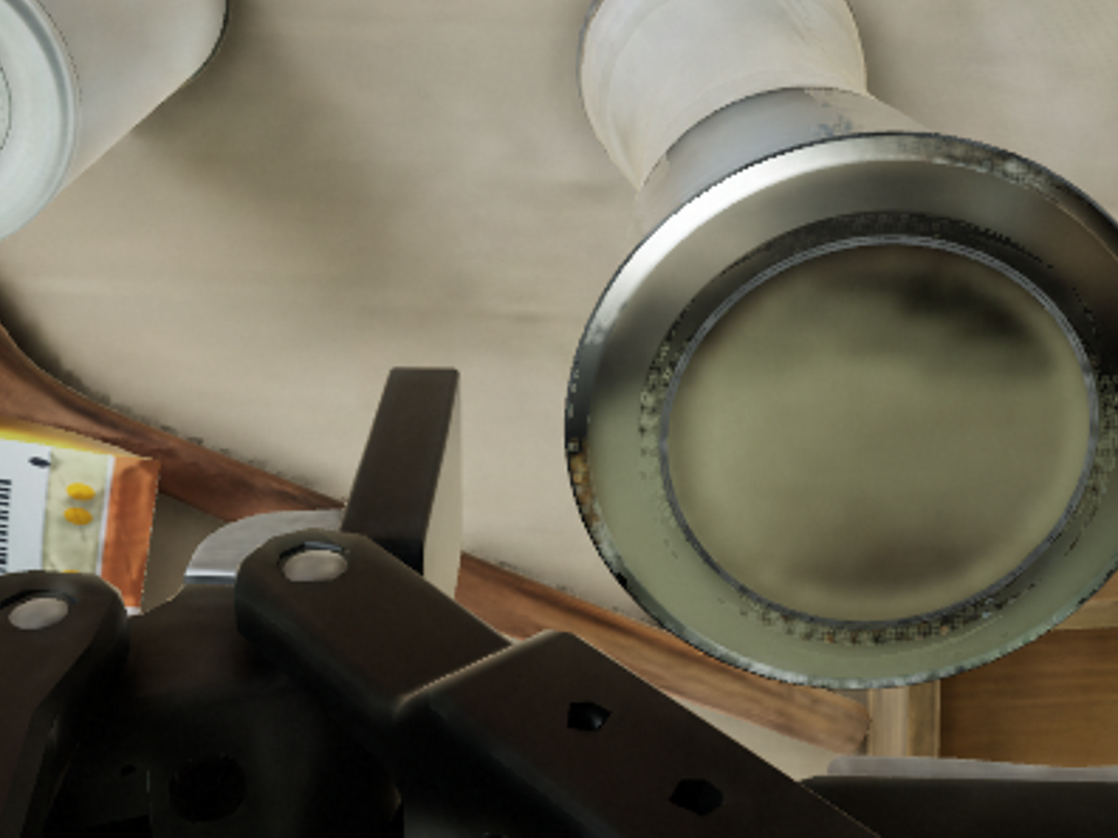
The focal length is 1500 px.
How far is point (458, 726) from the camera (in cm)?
8.7
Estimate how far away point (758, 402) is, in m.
0.16
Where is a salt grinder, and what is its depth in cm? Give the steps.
Position in the image: (966, 334)
Edges: (607, 565), (978, 141)
Apparent size = √((978 − 607)² + (565 − 141)²) = 563 px
Actual size ≈ 6.0 cm
Depth = focal length × actual size ÷ apparent size = 1500 × 6.0 ÷ 563 = 16.0 cm
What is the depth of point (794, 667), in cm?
16.9
